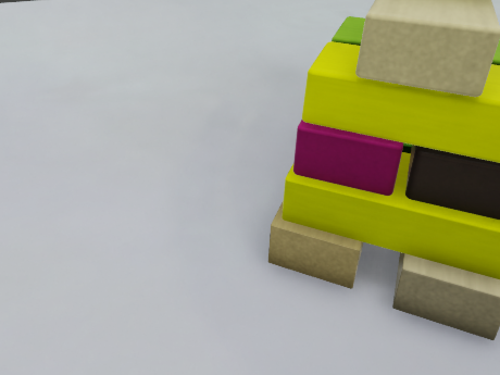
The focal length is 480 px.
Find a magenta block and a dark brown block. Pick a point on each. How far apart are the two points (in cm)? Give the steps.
Magenta block: pixel (364, 167), depth ≈ 12.4 cm
Dark brown block: pixel (437, 171), depth ≈ 11.7 cm
Gap in the image plane ≈ 1.5 cm
Depth gap = 12.4 − 11.7 = 0.7 cm
Total distance = √(gap in the image plane² + depth gap²) = √(1.5² + 0.7²) = 1.7 cm
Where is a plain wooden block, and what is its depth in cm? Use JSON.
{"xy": [466, 40], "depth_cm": 10.1}
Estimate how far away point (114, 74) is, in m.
0.284
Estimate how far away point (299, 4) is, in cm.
42.0
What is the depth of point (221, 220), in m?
0.164
